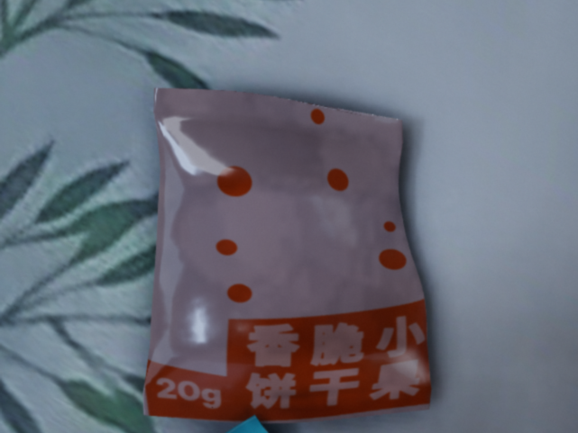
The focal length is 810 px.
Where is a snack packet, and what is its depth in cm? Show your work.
Position in the image: (266, 230)
Endpoints: (286, 422), (298, 100)
Size in the image = √((298 − 286)² + (422 − 100)²) = 322 px
Actual size ≈ 6.6 cm
Distance from the camera = focal length × actual size / size in the image = 810 × 6.6 / 322 = 16.6 cm
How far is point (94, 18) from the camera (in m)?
0.168
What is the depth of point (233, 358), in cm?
16.2
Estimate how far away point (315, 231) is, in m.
0.158
